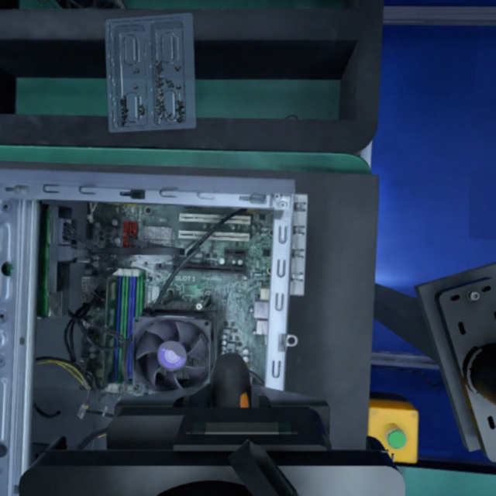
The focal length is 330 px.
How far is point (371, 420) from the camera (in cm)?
48.9
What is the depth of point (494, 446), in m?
0.363
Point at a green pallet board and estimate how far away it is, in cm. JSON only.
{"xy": [206, 156], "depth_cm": 42.4}
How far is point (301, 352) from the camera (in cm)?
41.0
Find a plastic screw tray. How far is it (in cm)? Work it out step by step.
Position in the image: (136, 33)
Opposite edges: (148, 15), (153, 130)
Size in the image = sqrt((153 - 148)^2 + (130 - 15)^2) = 115 px
Actual size: about 14.5 cm
Depth = focal length * actual size / size in the image = 330 * 14.5 / 115 = 41.6 cm
